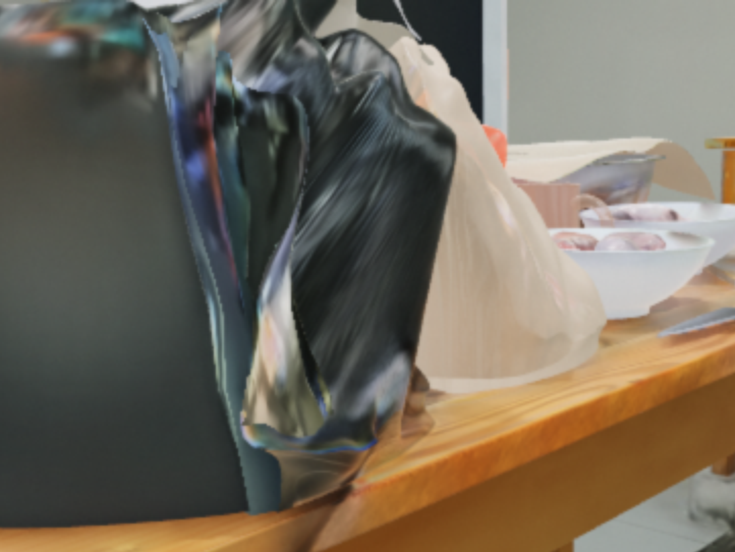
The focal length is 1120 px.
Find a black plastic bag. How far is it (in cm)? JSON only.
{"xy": [186, 218], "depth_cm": 44.8}
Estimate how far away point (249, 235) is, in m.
0.46
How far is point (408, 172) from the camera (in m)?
0.52
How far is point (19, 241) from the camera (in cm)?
43.8
